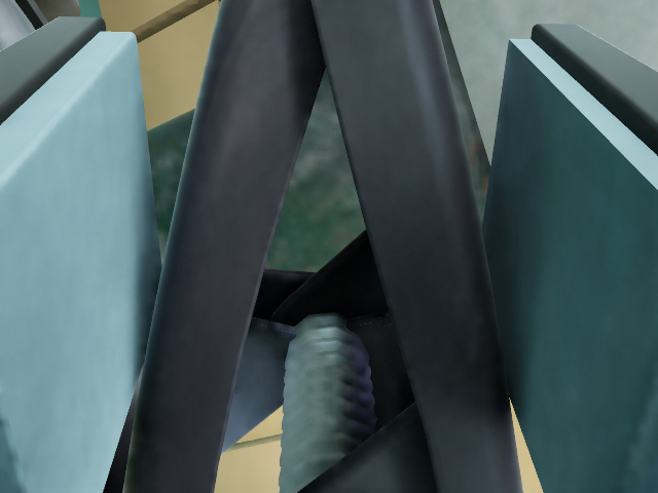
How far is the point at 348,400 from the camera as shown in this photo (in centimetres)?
9.8

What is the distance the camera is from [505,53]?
207mm

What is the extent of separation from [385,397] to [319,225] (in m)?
0.139

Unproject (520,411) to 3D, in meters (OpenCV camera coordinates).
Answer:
(0.016, 0.014, 0.062)

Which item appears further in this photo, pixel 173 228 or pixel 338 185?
pixel 338 185

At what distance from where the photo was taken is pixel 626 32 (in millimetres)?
193

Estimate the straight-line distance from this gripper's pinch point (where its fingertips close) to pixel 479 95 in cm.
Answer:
15.0

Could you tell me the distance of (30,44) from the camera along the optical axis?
5.6cm

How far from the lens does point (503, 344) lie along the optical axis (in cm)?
6.7

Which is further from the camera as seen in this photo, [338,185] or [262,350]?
[338,185]

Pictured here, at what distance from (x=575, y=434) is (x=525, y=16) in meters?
0.178

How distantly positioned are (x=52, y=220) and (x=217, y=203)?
16 millimetres

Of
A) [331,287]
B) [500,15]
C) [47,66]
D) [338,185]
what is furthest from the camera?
[338,185]

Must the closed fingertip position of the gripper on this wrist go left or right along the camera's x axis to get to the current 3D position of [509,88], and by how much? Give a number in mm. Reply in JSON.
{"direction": "right", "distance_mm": 17}

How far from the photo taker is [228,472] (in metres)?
1.937

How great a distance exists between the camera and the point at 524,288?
6.1 centimetres

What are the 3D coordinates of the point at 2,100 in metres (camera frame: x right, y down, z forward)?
(-0.020, -0.009, 0.045)

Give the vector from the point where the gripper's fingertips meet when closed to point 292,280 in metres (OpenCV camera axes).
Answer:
(-0.005, 0.013, 0.044)

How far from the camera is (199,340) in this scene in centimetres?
6.1

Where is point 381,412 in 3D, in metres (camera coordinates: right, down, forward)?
(0.009, 0.028, 0.122)

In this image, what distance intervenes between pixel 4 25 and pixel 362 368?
65mm

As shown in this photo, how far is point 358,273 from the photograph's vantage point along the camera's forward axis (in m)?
0.113

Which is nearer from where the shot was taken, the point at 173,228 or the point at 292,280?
the point at 173,228

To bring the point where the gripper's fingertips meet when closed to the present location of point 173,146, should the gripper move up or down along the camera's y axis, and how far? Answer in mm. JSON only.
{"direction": "up", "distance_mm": 34}

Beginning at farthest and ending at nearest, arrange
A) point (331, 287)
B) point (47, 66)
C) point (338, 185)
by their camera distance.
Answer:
1. point (338, 185)
2. point (331, 287)
3. point (47, 66)

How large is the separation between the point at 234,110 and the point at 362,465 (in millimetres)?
38
